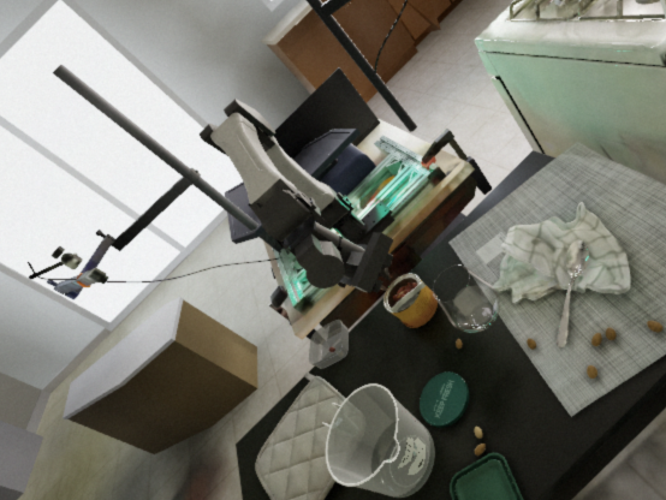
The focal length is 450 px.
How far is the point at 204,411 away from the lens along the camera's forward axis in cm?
246.2

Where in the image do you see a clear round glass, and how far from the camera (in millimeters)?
(474, 303), 685 millimeters

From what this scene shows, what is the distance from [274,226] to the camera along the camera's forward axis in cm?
69.5

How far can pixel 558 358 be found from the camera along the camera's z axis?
0.622 meters

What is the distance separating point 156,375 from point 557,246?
207.1 centimetres

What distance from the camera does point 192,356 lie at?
2.266 m

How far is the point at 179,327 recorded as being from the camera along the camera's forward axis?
2292mm

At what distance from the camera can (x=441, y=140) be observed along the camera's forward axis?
1104mm

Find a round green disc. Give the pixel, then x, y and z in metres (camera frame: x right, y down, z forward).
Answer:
[442, 387], at (0.178, 0.221, 0.724)

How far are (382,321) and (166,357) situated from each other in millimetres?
1615

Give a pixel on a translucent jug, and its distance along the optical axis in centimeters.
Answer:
(381,441), 73.3 centimeters

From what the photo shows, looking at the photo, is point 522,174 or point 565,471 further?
point 522,174

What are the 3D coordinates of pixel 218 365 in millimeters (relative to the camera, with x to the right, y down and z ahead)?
(-557, 568, 2323)

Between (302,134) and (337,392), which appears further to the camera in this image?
(302,134)

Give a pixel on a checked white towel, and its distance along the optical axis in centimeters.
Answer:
(545, 244), 71.0 centimeters

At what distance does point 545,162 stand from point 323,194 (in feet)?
1.532

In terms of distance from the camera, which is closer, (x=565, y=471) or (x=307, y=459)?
(x=565, y=471)

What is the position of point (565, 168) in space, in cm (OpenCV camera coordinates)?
(44.7, -15.6, 82.9)

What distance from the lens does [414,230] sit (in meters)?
1.137

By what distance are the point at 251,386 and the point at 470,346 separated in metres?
1.888

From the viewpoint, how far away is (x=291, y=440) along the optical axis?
0.880 m
